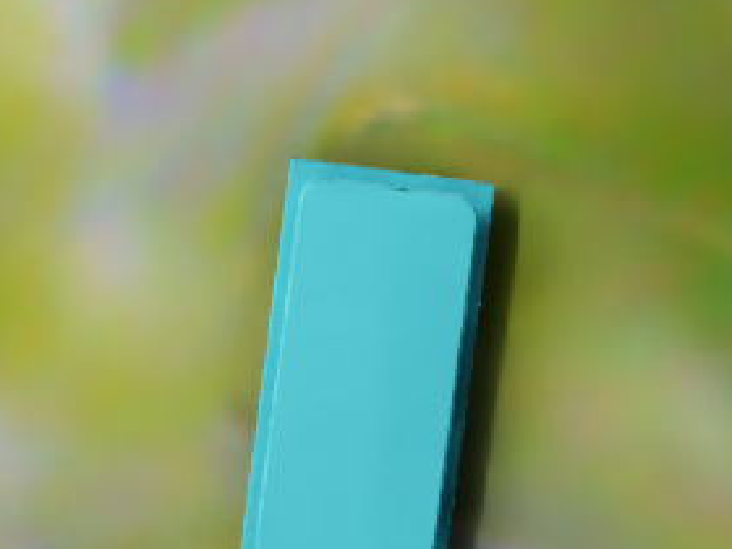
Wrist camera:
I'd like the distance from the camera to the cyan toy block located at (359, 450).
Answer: 0.122 m
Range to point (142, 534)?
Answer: 0.128 m
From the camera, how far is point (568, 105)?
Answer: 0.124 m
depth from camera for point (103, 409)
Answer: 0.127 m
